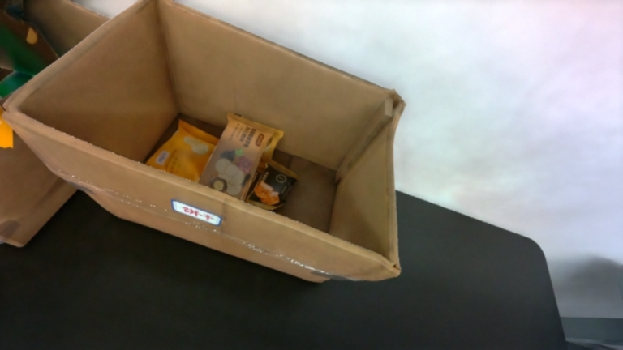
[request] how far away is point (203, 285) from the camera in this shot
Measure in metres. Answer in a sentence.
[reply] It's 0.305 m away.
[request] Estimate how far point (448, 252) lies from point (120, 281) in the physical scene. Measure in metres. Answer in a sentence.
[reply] It's about 0.457 m.
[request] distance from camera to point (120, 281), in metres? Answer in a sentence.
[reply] It's 0.283 m away.
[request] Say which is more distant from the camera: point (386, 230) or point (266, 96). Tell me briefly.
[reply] Probably point (266, 96).
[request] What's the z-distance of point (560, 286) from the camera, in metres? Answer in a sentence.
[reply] The camera is 0.703 m from point (560, 286).
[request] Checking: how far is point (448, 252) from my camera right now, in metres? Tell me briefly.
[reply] Around 0.429 m.
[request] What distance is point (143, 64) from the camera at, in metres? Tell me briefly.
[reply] Looks like 0.271 m.
